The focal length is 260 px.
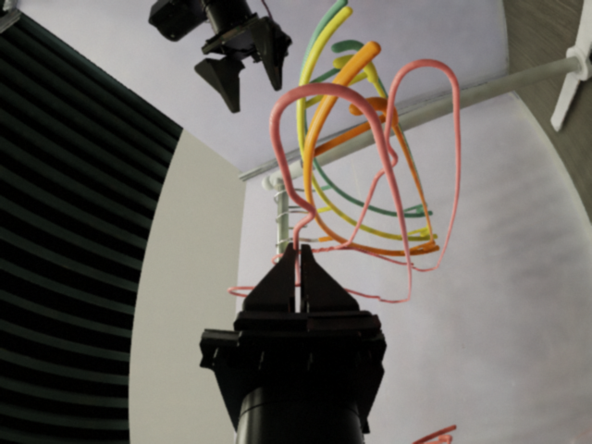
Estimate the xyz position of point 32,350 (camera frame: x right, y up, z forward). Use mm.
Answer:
(-1526, -743, 801)

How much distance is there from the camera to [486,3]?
31.8 cm

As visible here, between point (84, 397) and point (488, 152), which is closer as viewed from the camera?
point (488, 152)

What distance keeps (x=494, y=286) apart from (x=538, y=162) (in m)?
0.315

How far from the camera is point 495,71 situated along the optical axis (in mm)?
474

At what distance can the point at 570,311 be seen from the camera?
0.270 meters

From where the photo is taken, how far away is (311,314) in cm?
10.7

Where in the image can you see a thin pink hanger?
[274, 129]

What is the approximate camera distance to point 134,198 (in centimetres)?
163.2

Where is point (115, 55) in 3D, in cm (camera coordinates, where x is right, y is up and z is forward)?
(-46.8, 43.0, 45.7)

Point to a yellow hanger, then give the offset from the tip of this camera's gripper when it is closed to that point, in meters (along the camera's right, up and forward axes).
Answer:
(323, 37), offset (0.015, 0.143, -0.059)

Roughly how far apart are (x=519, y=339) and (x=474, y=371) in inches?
4.13

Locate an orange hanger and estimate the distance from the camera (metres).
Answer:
(319,118), 0.134 metres

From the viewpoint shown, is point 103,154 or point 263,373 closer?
point 263,373

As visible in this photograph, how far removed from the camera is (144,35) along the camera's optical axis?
429mm

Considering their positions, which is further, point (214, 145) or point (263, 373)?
point (214, 145)

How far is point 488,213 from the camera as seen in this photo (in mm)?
446

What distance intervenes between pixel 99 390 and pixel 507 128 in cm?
231.1

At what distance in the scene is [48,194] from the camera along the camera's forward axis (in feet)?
3.419

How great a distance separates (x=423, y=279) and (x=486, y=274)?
136 millimetres
